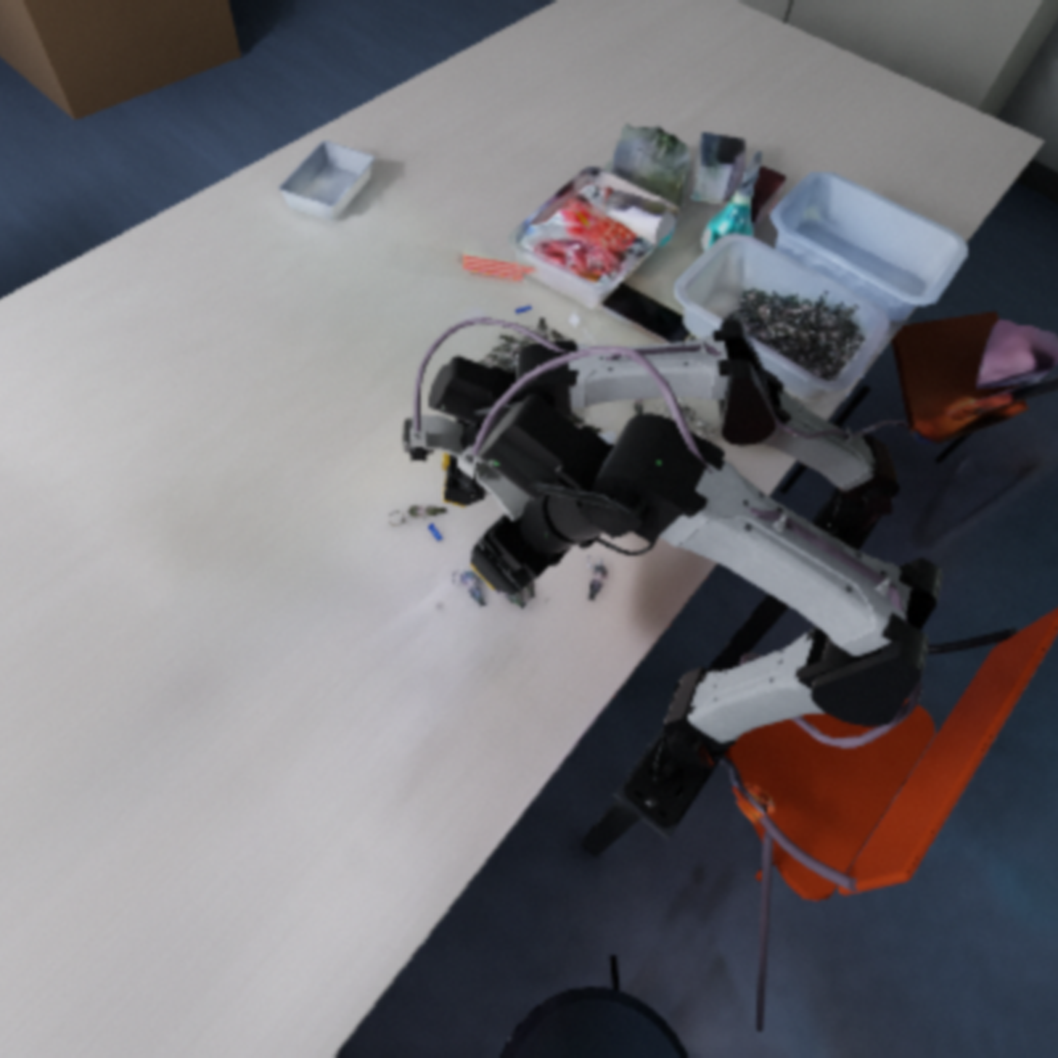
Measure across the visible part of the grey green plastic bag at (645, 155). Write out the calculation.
Real size ≈ 15.6 cm
Edges: (617, 140), (687, 178)
Size in the image = √((687 - 617)² + (178 - 140)²) = 80 px
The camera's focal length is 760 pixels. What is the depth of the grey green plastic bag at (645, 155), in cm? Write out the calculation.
Distance from the camera = focal length · real size / size in the image = 760 · 15.6 / 80 = 148.2 cm
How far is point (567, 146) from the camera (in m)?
1.62
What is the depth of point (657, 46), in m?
1.88
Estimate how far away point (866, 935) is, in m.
1.55
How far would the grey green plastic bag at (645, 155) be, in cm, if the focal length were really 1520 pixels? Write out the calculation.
Distance from the camera = focal length · real size / size in the image = 1520 · 15.6 / 80 = 296.4 cm
